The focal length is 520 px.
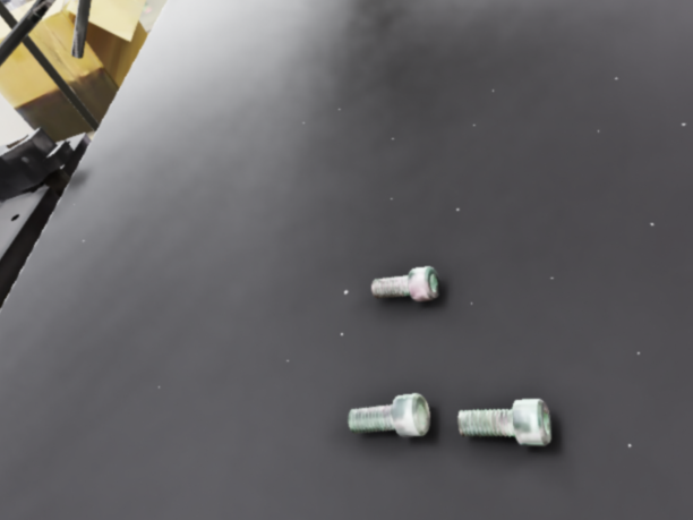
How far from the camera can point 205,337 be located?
225 millimetres

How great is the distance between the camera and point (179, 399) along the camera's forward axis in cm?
20.7

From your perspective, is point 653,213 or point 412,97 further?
point 412,97

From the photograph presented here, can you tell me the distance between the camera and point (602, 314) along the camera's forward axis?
0.17m

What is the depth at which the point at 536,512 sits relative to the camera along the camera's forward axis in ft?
0.45

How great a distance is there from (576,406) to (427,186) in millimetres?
119

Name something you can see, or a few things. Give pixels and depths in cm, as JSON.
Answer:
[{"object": "bolt", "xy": [538, 428], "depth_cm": 14.0}]

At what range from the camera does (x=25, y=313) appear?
28.6 cm

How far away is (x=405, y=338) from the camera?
0.619 feet

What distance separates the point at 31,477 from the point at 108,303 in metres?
0.09

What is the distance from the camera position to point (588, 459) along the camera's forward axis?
0.14 meters

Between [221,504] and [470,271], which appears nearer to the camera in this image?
[221,504]

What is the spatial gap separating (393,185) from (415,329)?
0.08m

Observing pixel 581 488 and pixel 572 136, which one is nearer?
pixel 581 488

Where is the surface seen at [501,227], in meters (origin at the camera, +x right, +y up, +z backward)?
(0.061, 0.013, -0.207)

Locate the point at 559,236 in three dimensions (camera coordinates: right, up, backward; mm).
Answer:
(79, 9, -194)

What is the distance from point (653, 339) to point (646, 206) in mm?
56

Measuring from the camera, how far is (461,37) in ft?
1.04
